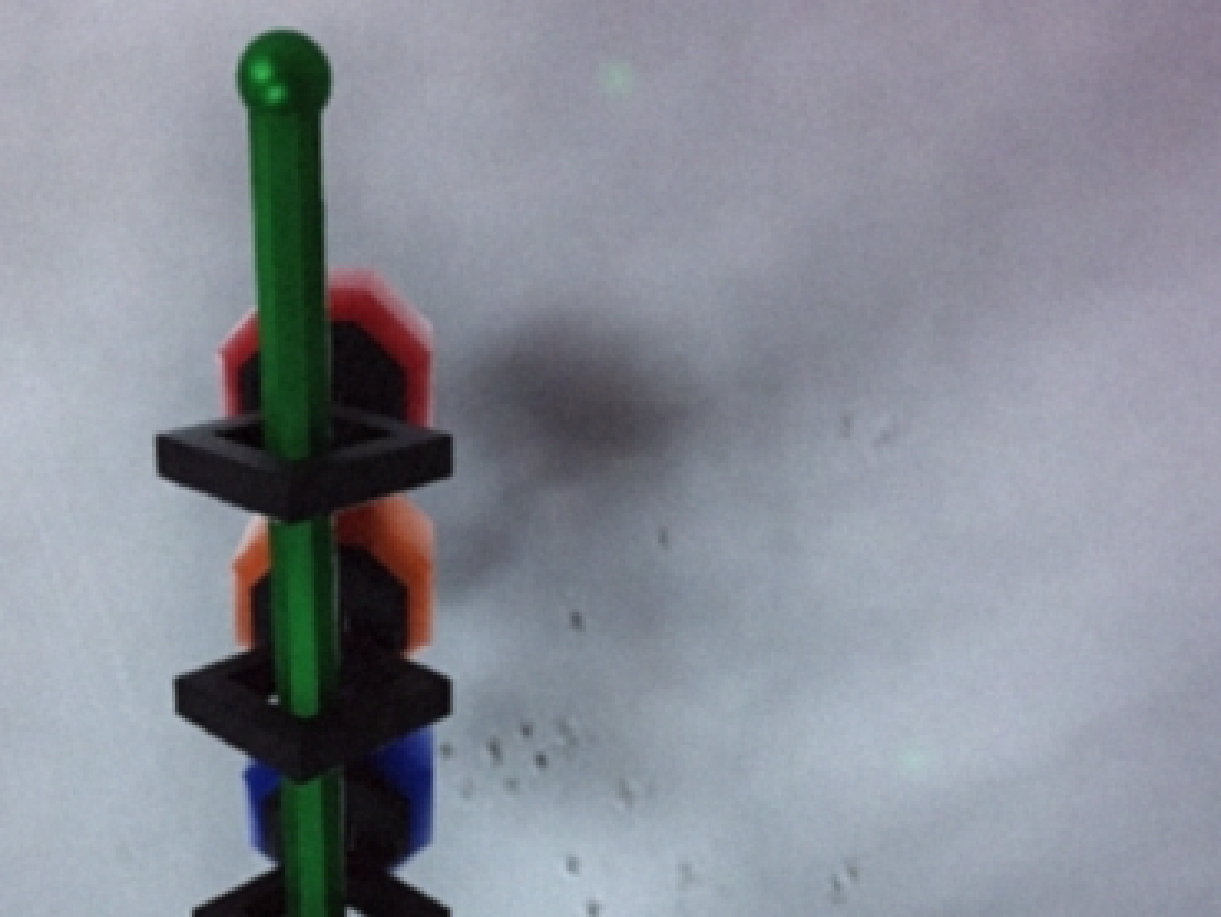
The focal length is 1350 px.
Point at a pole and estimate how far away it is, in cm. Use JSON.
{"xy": [276, 61], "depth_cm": 7.3}
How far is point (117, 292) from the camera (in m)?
0.129
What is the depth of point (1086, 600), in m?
0.142
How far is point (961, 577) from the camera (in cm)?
14.0
